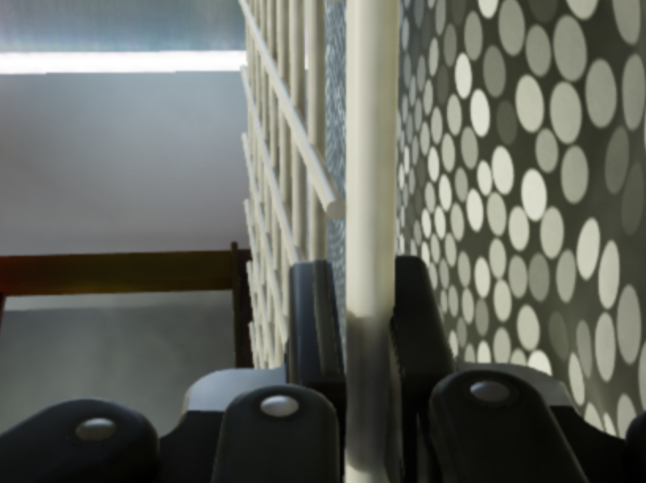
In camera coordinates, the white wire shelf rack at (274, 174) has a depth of 22.2 cm.
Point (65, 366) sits 193.7 cm from the camera.
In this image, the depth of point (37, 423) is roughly 9.4 cm.
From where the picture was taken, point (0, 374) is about 191.3 cm away.
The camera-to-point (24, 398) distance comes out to 187.8 cm.
